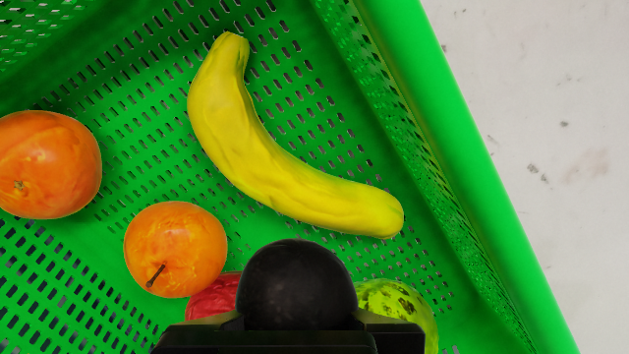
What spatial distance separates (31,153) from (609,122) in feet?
1.035

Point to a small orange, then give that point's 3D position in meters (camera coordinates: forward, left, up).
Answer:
(172, 244), at (0.239, 0.079, -0.038)

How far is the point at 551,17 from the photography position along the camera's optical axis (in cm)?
22.4

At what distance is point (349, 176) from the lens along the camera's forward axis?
263 millimetres

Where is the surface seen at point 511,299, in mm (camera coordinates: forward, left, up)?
(199, -91, -57)

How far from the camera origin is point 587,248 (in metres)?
0.303

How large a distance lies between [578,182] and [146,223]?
0.876 feet

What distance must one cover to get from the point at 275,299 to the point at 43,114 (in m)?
0.154

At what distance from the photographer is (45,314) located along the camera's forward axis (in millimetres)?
306

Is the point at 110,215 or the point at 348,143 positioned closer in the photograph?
the point at 348,143

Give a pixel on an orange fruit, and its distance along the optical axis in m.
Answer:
(36, 182), 0.208 m

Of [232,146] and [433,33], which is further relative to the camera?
[232,146]

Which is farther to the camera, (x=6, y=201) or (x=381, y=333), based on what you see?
(x=6, y=201)

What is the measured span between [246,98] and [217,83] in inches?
0.63

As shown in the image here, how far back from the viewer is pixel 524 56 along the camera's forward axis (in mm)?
234

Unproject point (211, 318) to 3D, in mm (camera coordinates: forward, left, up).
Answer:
(162, 39, -53)

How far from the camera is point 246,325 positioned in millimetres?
175

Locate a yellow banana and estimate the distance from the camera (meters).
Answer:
(258, 154), 0.215 meters

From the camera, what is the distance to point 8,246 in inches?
9.33

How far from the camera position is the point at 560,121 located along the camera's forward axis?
0.254 meters
